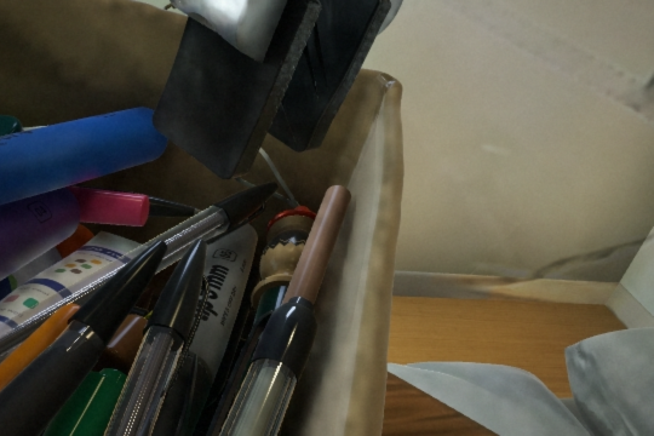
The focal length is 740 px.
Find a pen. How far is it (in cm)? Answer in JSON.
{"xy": [269, 402], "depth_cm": 14.4}
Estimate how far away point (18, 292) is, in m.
0.182
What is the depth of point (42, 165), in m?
0.190
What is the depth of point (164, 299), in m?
0.155
